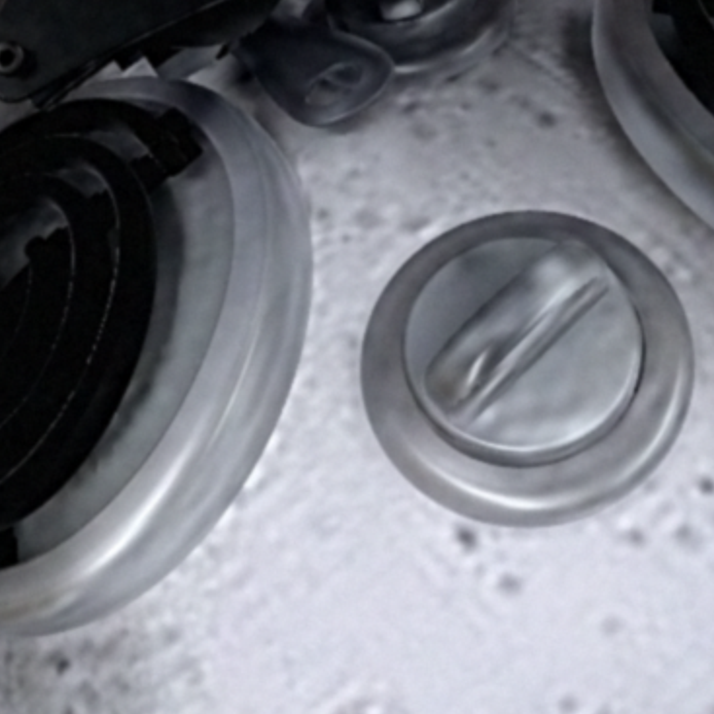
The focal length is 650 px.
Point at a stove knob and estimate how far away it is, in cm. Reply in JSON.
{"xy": [520, 325], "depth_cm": 8.3}
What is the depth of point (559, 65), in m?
0.129
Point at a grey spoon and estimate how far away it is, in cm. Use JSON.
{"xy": [288, 55], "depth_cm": 13.8}
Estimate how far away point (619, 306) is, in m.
0.091
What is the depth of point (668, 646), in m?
0.080
